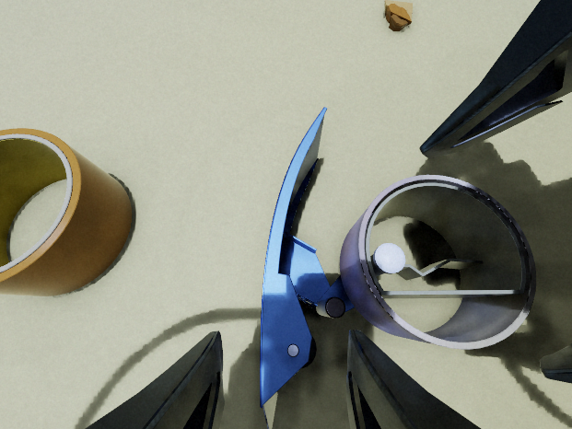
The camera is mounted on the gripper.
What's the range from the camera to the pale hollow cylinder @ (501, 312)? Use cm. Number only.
12.6
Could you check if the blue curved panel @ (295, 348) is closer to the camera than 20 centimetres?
yes
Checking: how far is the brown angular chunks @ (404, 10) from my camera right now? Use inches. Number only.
9.4
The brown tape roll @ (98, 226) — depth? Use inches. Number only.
6.1
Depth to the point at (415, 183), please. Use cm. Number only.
14.1
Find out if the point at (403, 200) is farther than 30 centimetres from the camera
no
